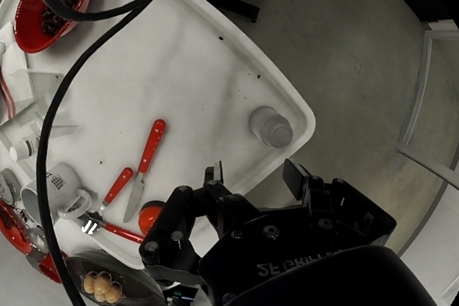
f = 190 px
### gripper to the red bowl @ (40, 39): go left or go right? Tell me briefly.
My answer: left.

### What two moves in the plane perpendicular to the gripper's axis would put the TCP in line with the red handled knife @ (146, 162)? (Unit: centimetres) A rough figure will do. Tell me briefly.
The gripper should go 13 cm left and 3 cm down.

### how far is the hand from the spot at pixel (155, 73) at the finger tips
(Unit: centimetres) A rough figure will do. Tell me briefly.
Distance is 17 cm.

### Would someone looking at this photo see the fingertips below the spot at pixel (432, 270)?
No.

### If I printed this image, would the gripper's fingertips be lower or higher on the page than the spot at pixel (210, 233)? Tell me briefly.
In the image, the gripper's fingertips appear higher than the spot at pixel (210, 233).

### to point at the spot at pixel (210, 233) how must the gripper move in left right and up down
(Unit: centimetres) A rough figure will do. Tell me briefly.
Adjust 4 cm left and 18 cm down.

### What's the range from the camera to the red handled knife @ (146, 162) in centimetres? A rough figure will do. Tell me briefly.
I'd say 26 cm.

